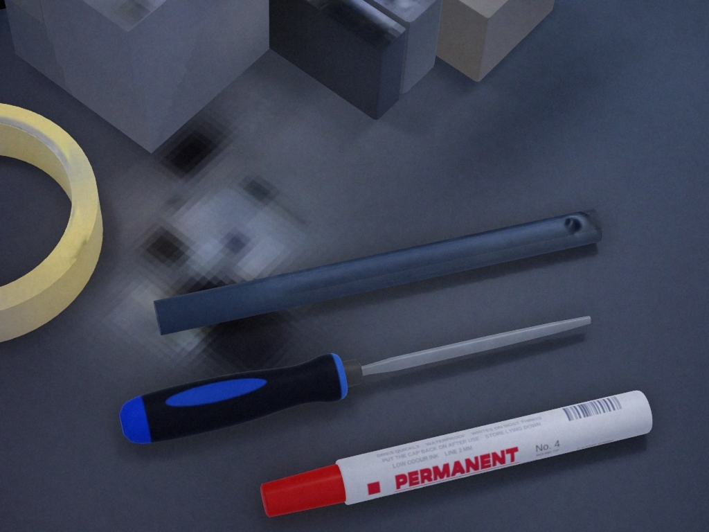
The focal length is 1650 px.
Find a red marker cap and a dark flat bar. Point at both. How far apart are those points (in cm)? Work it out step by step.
Red marker cap: at (310, 483), depth ≈ 59.5 cm
Dark flat bar: at (441, 260), depth ≈ 65.1 cm
Gap across the image ≈ 9.5 cm
Depth gap = 65.1 - 59.5 = 5.6 cm
Total distance = √(gap across the image² + depth gap²) = √(9.5² + 5.6²) = 11.0 cm
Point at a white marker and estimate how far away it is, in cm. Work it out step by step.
Location: (387, 465)
Edge pixels: (343, 482), (650, 409)
Size in the image = √((650 - 343)² + (482 - 409)²) = 316 px
Actual size ≈ 11.8 cm
Depth = focal length · actual size / size in the image = 1650 · 11.8 / 316 = 61.6 cm
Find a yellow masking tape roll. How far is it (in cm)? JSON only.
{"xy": [25, 143], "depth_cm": 67.0}
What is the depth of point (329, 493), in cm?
59.6
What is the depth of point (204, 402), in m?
0.606
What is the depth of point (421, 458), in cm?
60.1
